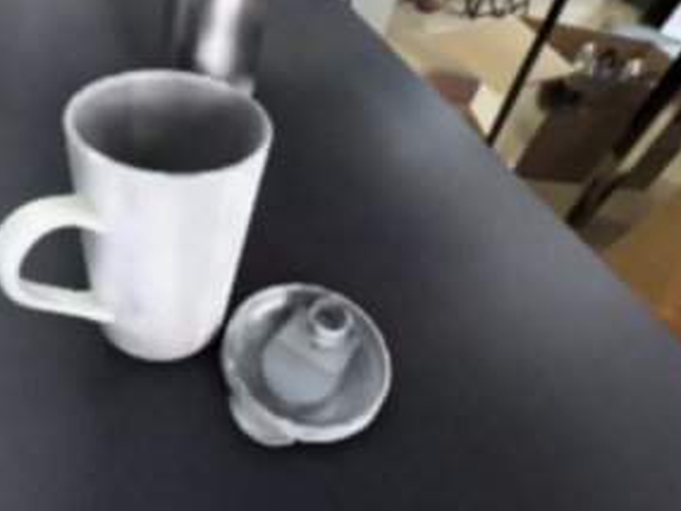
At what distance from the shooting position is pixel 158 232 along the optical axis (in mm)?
188

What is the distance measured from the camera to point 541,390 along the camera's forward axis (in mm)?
324

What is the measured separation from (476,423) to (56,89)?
410 millimetres

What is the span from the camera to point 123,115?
0.22 meters

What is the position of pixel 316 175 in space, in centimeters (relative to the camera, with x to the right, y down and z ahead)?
(-2.3, -6.7, 41.6)

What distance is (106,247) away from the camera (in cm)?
19.8

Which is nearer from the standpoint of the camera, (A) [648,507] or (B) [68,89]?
(A) [648,507]

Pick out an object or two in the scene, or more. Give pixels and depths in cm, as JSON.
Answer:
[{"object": "plastic lid", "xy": [318, 352], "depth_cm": 28.1}, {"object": "white mug", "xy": [180, 149], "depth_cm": 24.9}]

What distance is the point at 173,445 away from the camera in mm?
232

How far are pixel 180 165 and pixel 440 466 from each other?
0.649 feet

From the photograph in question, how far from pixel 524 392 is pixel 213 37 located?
1.127 ft

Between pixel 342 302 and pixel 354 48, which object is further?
pixel 354 48

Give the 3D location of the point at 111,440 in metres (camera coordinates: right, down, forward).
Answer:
(-0.105, 0.083, 0.224)

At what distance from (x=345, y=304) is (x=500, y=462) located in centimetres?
10.7

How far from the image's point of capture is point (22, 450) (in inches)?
8.20

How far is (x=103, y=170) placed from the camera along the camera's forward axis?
6.61 inches

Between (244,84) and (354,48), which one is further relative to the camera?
(354,48)

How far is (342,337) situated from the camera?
0.29m
